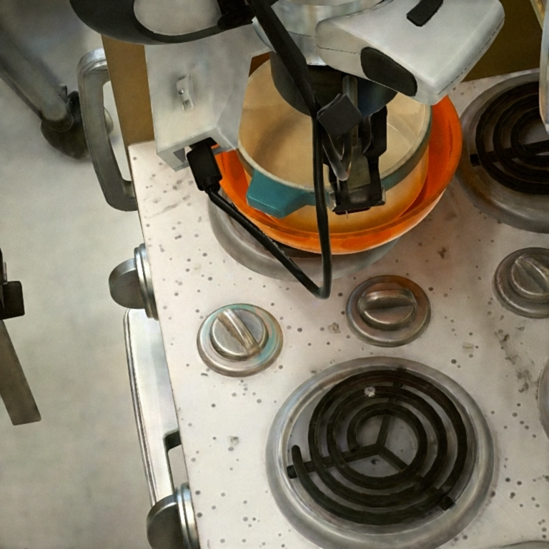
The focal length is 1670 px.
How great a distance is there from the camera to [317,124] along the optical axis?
0.71 meters

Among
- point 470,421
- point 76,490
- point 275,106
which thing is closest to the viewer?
point 470,421

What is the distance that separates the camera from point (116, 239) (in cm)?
182.8

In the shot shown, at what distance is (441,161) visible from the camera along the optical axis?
1.07m

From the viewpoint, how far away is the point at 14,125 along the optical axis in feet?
6.37

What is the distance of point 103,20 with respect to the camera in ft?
2.45

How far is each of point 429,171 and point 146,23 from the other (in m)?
0.38

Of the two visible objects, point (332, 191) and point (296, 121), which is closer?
point (332, 191)

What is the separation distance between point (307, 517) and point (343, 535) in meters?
0.02

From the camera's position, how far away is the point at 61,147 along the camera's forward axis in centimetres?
189.1

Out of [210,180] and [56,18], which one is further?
[56,18]

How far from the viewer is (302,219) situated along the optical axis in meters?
1.03

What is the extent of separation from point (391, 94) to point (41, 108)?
1.00 m

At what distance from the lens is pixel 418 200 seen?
3.530ft

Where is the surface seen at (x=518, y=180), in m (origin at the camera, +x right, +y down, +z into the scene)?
(0.158, -0.061, 1.083)

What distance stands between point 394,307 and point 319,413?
0.306ft

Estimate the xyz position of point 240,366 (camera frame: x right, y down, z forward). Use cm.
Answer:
(-2.1, 5.6, 102.7)

